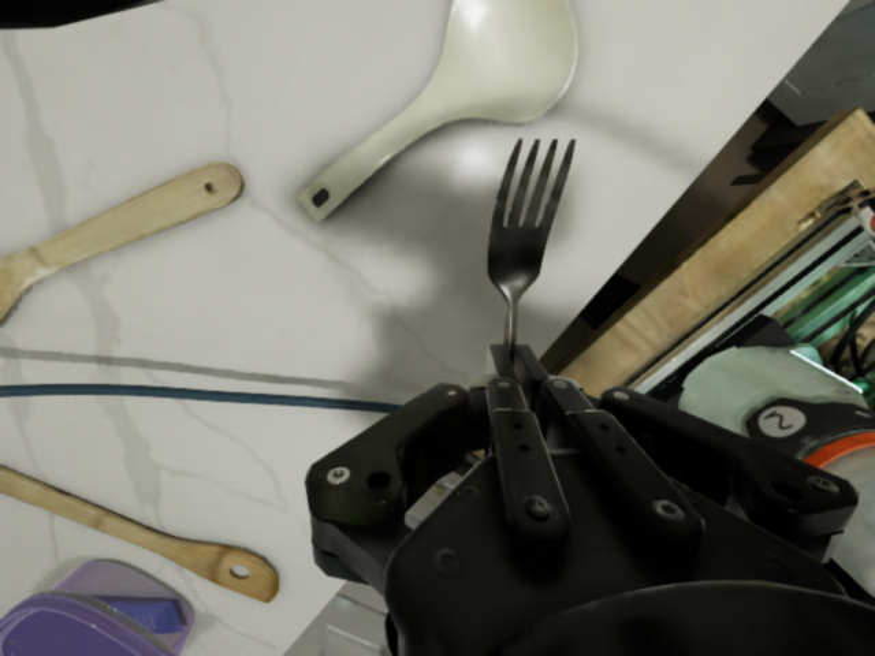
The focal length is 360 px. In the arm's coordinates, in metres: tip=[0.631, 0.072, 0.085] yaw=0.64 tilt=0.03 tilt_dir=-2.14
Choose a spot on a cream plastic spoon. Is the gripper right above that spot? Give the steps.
Cream plastic spoon: at (524, 43)
Where the gripper would land: (484, 300)
Error right in the picture ≈ 0.011 m
Error up in the picture ≈ 0.157 m
Picture right, in the arm's axes = (cos(yaw), sin(yaw)) = (cos(0.64), sin(0.64)) = (0.802, 0.597)
Picture up, in the arm's axes = (-sin(yaw), cos(yaw)) = (-0.597, 0.802)
Move = error right · picture right + error up · picture up = 0.011 · (0.802, 0.597) + 0.157 · (-0.597, 0.802) = (-0.085, 0.132) m
New position = tip + move = (0.631, 0.072) + (-0.085, 0.132) = (0.546, 0.204) m
Distance to move = √((-0.085)² + 0.132²) = 0.157 m
Lined up (within 0.02 m)? 0.157 ≥ 0.02, so no
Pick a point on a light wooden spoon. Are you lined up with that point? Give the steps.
Light wooden spoon: at (51, 253)
Where the gripper would land: (484, 300)
Error right in the picture ≈ -0.313 m
Error up in the picture ≈ 0.028 m
Picture right, in the arm's axes = (cos(yaw), sin(yaw)) = (cos(0.64), sin(0.64)) = (0.802, 0.597)
Picture up, in the arm's axes = (-sin(yaw), cos(yaw)) = (-0.597, 0.802)
Move = error right · picture right + error up · picture up = -0.313 · (0.802, 0.597) + 0.028 · (-0.597, 0.802) = (-0.268, -0.164) m
New position = tip + move = (0.631, 0.072) + (-0.268, -0.164) = (0.363, -0.092) m
Distance to move = √((-0.268)² + (-0.164)²) = 0.314 m
Lined up (within 0.02 m)? 0.314 ≥ 0.02, so no
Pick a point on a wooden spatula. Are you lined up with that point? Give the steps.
Wooden spatula: at (186, 555)
Where the gripper would land: (484, 300)
Error right in the picture ≈ -0.283 m
Error up in the picture ≈ -0.274 m
Picture right, in the arm's axes = (cos(yaw), sin(yaw)) = (cos(0.64), sin(0.64)) = (0.802, 0.597)
Picture up, in the arm's axes = (-sin(yaw), cos(yaw)) = (-0.597, 0.802)
Move = error right · picture right + error up · picture up = -0.283 · (0.802, 0.597) + (-0.274) · (-0.597, 0.802) = (-0.063, -0.389) m
New position = tip + move = (0.631, 0.072) + (-0.063, -0.389) = (0.568, -0.317) m
Distance to move = √((-0.063)² + (-0.389)²) = 0.394 m
Lined up (within 0.02 m)? 0.394 ≥ 0.02, so no
